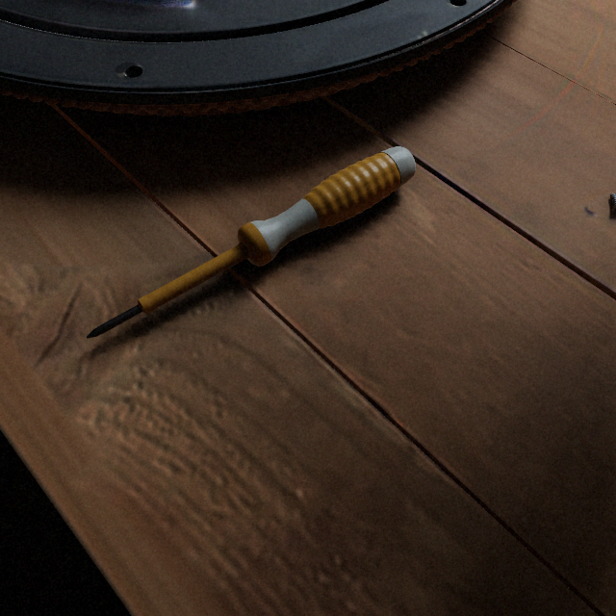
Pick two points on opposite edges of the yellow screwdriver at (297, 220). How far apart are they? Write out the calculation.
Actual size ≈ 13.7 cm
Opposite edges: (87, 337), (413, 156)
Size in pixels = √((413 − 87)² + (337 − 156)²) = 373 px
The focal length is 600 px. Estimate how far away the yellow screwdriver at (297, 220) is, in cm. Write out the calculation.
Depth = focal length × actual size ÷ size in pixels = 600 × 13.7 ÷ 373 = 22.0 cm
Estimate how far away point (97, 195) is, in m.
0.245
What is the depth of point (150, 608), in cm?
16.4
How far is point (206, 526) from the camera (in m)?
0.175
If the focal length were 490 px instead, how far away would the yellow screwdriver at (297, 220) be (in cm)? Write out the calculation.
Depth = focal length × actual size ÷ size in pixels = 490 × 13.7 ÷ 373 = 18.0 cm
